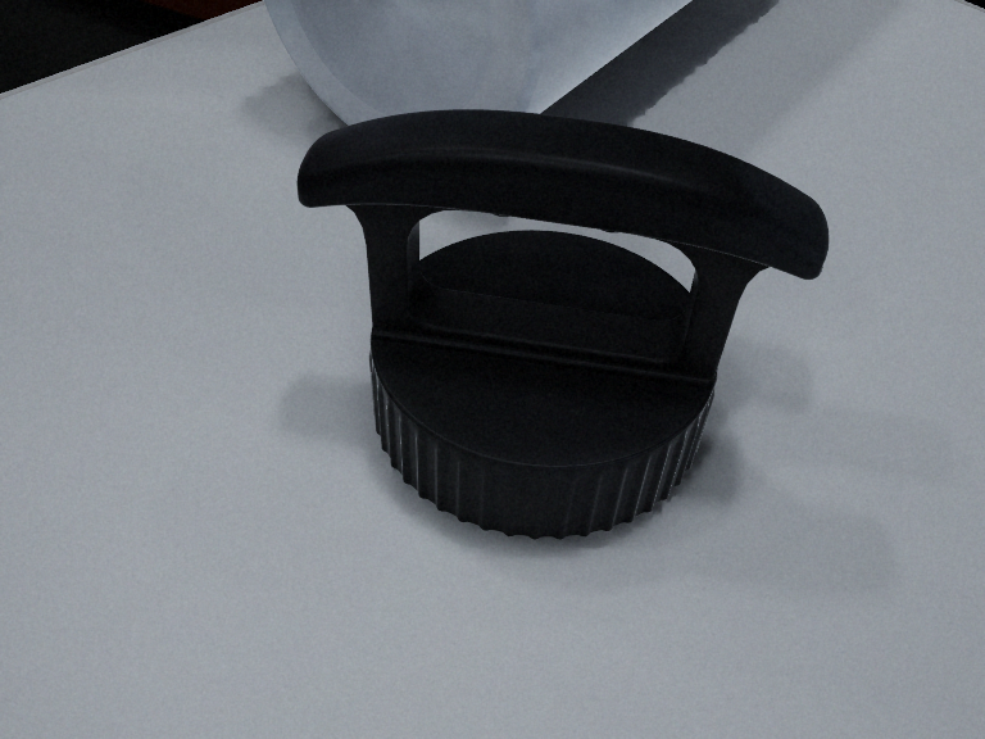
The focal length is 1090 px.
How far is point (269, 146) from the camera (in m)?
0.295
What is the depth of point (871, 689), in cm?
18.6
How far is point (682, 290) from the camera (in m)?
0.226
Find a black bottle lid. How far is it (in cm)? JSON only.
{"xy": [549, 349], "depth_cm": 20.8}
